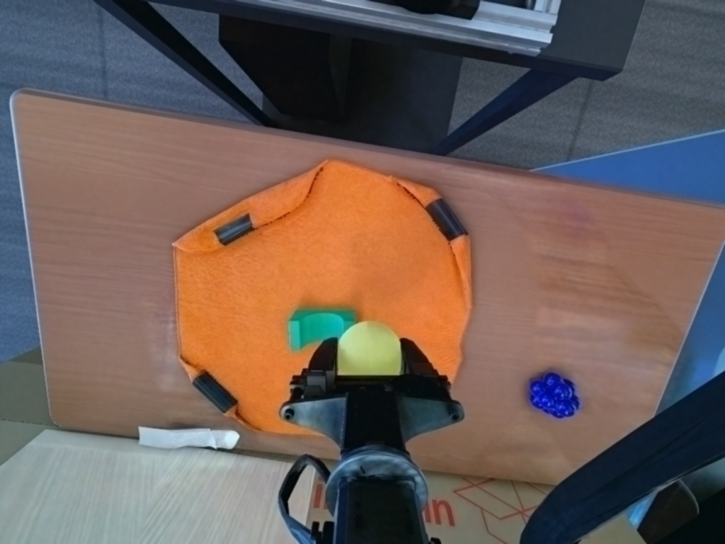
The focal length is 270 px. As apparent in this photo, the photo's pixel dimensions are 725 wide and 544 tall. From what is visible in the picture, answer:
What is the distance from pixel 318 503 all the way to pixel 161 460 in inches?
7.03

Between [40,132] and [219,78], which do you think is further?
[219,78]

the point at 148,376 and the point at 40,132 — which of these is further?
the point at 148,376

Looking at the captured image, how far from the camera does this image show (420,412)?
14.8 cm

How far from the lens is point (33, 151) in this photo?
0.788ft

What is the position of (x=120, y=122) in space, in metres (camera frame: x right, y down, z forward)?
(-0.210, -0.130, 0.235)

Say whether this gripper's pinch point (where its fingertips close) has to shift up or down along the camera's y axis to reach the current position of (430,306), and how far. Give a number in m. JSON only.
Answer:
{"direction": "up", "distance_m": 0.026}

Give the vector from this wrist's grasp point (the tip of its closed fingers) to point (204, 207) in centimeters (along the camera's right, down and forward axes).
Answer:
(-15.2, -12.1, 4.0)

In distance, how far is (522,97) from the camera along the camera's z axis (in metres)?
0.341

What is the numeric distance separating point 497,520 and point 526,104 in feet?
1.641

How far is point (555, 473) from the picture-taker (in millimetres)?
328

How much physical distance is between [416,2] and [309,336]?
279 mm

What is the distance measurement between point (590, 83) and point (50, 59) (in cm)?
166.5

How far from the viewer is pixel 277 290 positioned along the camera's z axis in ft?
0.887

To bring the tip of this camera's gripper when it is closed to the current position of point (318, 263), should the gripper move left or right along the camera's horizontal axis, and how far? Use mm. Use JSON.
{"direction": "left", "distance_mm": 48}

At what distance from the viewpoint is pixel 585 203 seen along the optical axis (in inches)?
9.94

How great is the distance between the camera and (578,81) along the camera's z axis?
0.845m

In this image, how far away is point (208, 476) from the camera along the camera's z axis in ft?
0.949

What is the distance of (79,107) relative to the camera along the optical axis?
0.761 ft

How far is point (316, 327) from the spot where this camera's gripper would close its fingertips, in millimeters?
74

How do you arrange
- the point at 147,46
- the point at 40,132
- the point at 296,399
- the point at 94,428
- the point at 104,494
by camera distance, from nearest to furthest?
the point at 296,399 < the point at 40,132 < the point at 104,494 < the point at 94,428 < the point at 147,46

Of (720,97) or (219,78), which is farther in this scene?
(720,97)

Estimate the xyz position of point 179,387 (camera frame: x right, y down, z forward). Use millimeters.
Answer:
(-202, 127, 298)

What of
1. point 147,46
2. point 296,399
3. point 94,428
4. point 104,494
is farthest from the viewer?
point 147,46

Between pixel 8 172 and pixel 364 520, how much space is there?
1494mm

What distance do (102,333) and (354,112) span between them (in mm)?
711

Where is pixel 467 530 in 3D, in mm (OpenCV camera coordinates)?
(109, 267, 279)
